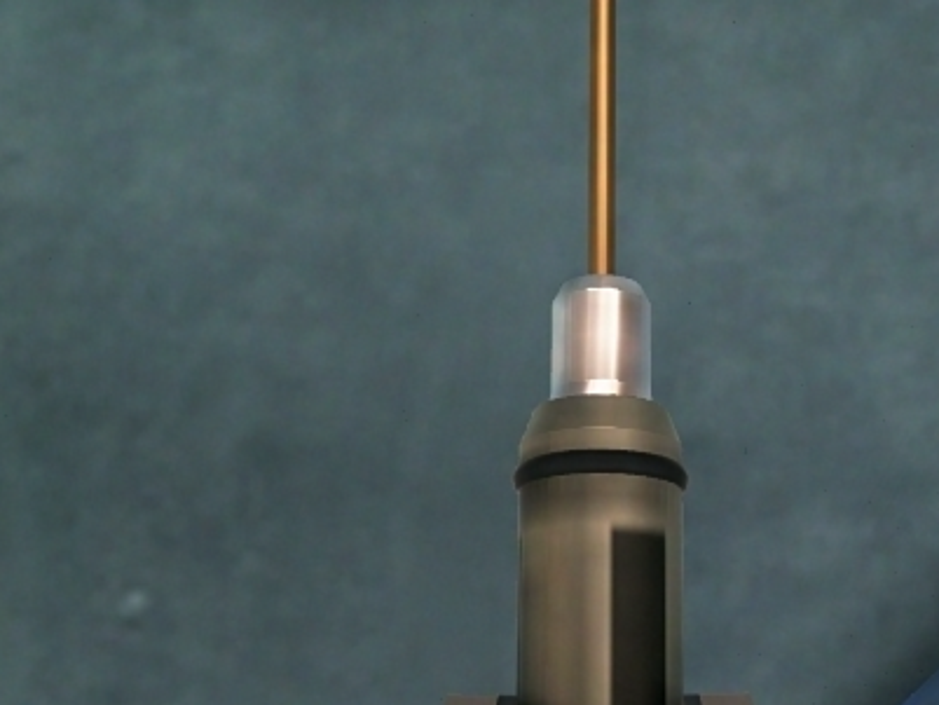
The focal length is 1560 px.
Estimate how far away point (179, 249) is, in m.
0.256
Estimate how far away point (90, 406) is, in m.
0.257
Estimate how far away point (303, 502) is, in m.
0.259
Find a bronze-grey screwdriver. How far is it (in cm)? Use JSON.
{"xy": [624, 563], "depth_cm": 15.5}
